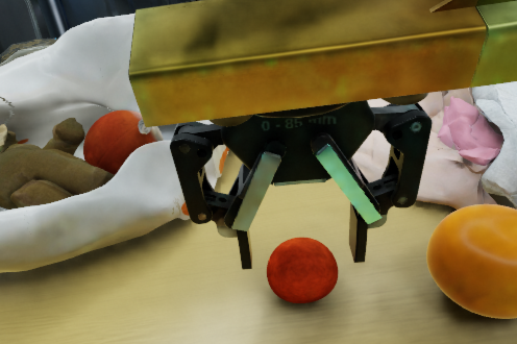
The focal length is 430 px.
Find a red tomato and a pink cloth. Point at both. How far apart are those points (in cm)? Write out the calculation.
Red tomato: at (311, 279), depth ≈ 28.3 cm
Pink cloth: at (465, 128), depth ≈ 38.4 cm
Offset in the image plane ≈ 19.6 cm
Depth offset = 38.4 - 28.3 = 10.1 cm
Straight-line distance = √(offset in the image plane² + depth offset²) = √(19.6² + 10.1²) = 22.0 cm
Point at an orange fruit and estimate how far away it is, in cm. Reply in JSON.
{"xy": [512, 269], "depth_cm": 24.4}
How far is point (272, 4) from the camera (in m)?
0.137
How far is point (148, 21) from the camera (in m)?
0.140
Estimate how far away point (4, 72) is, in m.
0.474
